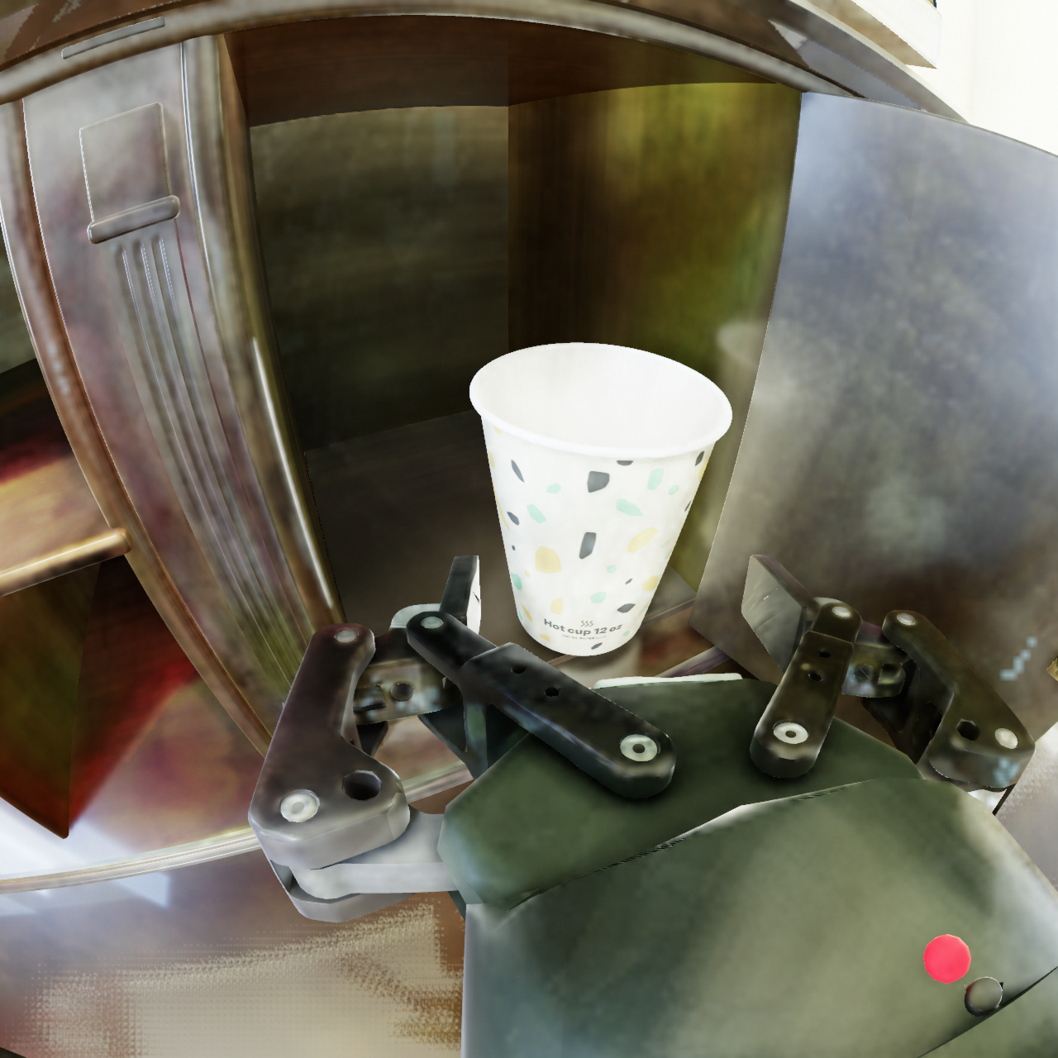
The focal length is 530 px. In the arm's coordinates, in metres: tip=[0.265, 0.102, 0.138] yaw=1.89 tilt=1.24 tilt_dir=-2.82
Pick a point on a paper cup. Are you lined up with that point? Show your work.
Paper cup: pixel (560, 427)
Going straight down, the gripper lands at: (591, 686)
Gap right in the picture ≈ -0.013 m
Gap up in the picture ≈ 0.077 m
Picture right, in the arm's axes = (cos(yaw), sin(yaw)) = (cos(1.89), sin(1.89)) = (-0.314, 0.949)
Picture up, in the arm's axes = (-sin(yaw), cos(yaw)) = (-0.949, -0.314)
Move = gap right × picture right + gap up × picture up = -0.013 × (-0.314, 0.949) + 0.077 × (-0.949, -0.314) = (-0.069, -0.037) m
Target = tip + move = (0.265, 0.102) + (-0.069, -0.037) = (0.196, 0.065) m
Length of the move = √((-0.069)² + (-0.037)²) = 0.078 m
Lined up (within 0.02 m)? 0.078 ≥ 0.02, so no
